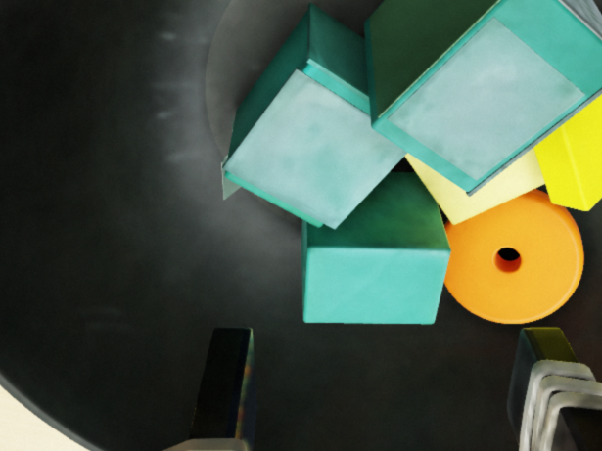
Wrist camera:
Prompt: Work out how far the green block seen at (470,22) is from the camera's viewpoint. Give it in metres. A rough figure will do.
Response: Estimated at 0.11 metres.

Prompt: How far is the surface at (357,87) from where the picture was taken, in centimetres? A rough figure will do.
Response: It's 13 centimetres away.

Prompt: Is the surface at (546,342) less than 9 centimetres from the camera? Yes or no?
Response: No.

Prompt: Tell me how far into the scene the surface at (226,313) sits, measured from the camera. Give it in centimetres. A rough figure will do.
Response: It's roughly 18 centimetres from the lens.

